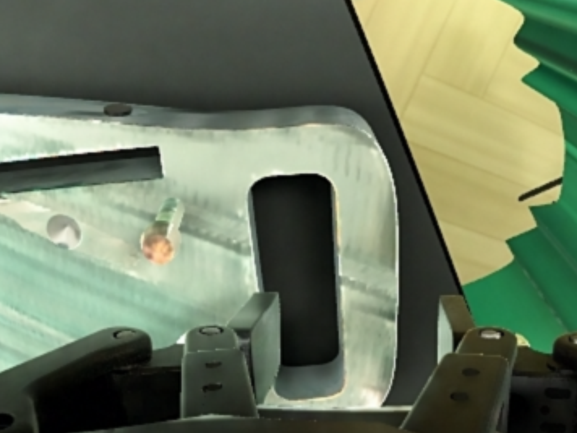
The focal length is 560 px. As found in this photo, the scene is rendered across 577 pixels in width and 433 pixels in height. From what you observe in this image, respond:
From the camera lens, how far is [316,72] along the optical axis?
0.18 m

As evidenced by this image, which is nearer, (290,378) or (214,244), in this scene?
(214,244)

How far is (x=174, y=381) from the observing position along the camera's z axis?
11.4 centimetres

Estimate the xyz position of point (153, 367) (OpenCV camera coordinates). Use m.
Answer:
(-0.029, 0.032, 0.114)

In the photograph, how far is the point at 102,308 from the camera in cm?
19.3

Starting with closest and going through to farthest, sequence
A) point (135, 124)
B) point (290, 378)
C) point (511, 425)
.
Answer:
point (511, 425) → point (135, 124) → point (290, 378)

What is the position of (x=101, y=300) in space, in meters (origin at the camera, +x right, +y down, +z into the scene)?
(-0.067, 0.030, 0.191)

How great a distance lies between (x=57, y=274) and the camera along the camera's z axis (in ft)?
0.61

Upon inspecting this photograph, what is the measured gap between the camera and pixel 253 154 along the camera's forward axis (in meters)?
0.17

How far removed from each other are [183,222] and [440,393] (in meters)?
0.12

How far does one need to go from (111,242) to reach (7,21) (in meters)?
0.08

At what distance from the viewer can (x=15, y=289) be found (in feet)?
0.62

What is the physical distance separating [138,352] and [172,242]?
0.147 ft

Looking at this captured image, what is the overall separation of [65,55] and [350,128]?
9.8 centimetres

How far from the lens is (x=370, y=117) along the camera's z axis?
0.18m

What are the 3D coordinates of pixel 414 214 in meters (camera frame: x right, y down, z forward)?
(0.046, -0.001, 0.202)

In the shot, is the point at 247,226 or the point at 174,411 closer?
the point at 174,411

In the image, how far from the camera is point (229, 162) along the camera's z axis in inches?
6.68

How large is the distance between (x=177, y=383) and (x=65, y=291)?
0.09m

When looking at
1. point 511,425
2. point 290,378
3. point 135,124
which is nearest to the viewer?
point 511,425

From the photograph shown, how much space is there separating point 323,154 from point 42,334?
12.6 centimetres

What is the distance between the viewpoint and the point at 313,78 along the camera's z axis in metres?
0.18

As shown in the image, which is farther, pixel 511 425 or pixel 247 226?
pixel 247 226
